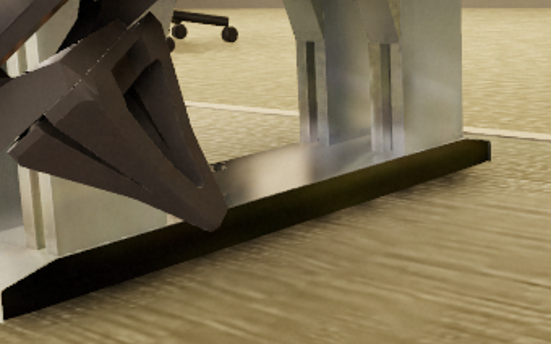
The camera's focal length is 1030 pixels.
Compare the depth of pixel [499, 122] and pixel [247, 174]; which is closer to the camera? -> Between pixel [247, 174] and pixel [499, 122], the nearer to the camera turns out to be pixel [247, 174].
What is the depth value of pixel [469, 111]? A rough figure will do. -> The camera sees pixel [469, 111] at a depth of 7 feet.
Quick one: depth of pixel [226, 255]? A rough figure will do. -> The range from the camera to pixel [226, 255] is 4 feet.
Work out how far pixel [355, 343] is from the camera's viewpoint. A rough figure will do. -> The camera is separated from pixel [355, 343] by 3 feet.
How much is the distance from pixel [355, 343] to pixel [452, 140]? A rough figure will do. -> Taking depth into account, pixel [355, 343] and pixel [452, 140] are 2 feet apart.
